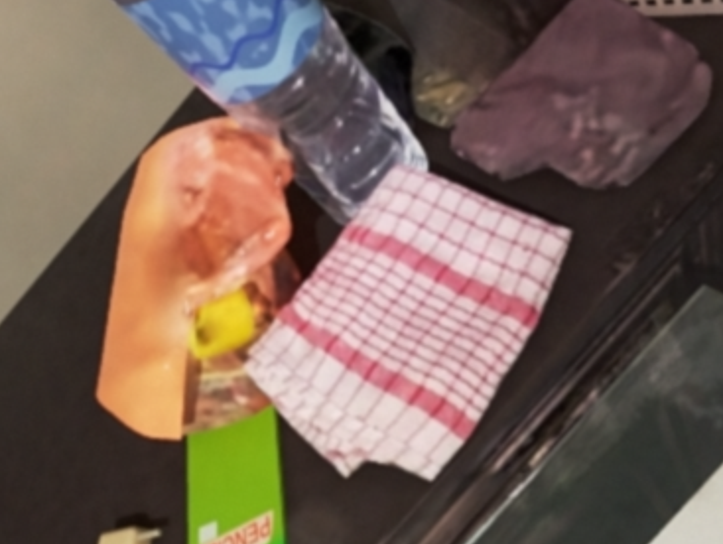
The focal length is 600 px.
The orange plastic bag near <192, 251> sits 347 mm from the camera.
A straight line from the dark purple rag near <609, 99> to the red checked cloth near <412, 251> would be 127 mm long.
The estimated depth of the dark purple rag near <609, 99> from the camera is 325 mm.
Seen from the camera, the red checked cloth near <412, 251> lies at a depth of 341 mm.
The segment joining the orange plastic bag near <192, 251> and the point at <467, 282> has a length of 155 mm.
The estimated depth of the point at <444, 452> from the camera is 294 mm.
Between the point at <452, 330> and the point at <26, 241>, the one lying at greater depth is the point at <26, 241>.
